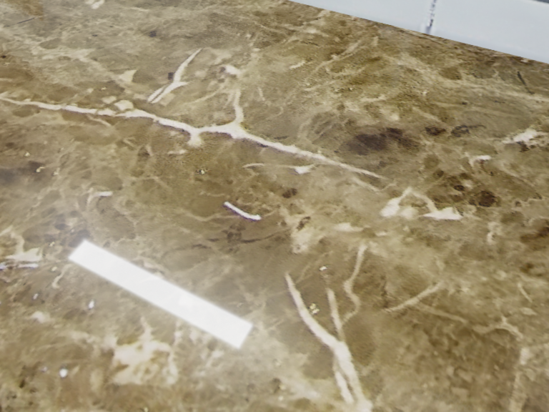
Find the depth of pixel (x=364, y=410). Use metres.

0.217

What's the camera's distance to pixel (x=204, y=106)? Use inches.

13.9

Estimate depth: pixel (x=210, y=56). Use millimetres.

391

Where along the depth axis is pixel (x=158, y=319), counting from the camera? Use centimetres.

24.8

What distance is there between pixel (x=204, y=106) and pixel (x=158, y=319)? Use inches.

6.6

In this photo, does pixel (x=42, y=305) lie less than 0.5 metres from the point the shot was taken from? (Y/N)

Y.

